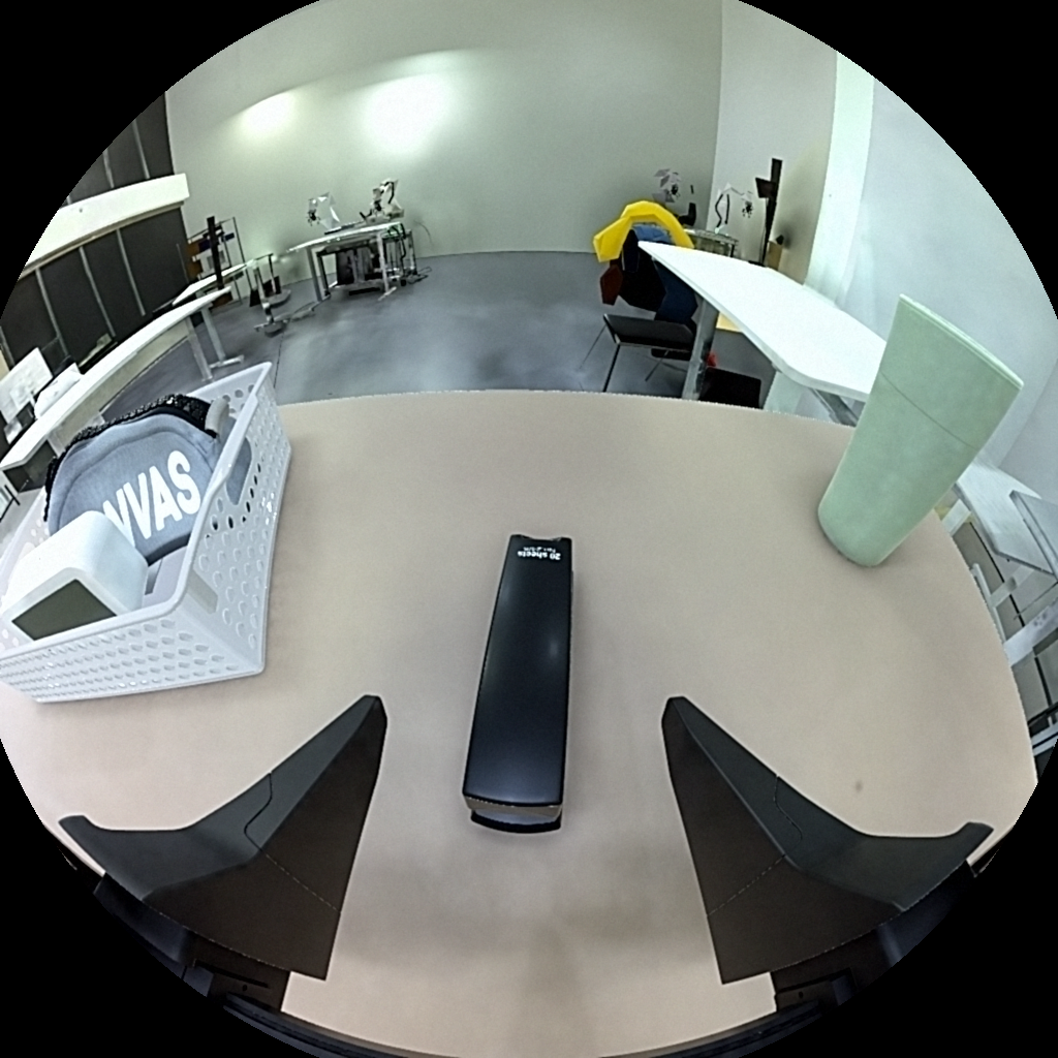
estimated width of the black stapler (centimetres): 2.7
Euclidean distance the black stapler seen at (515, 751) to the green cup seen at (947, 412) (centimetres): 23.5
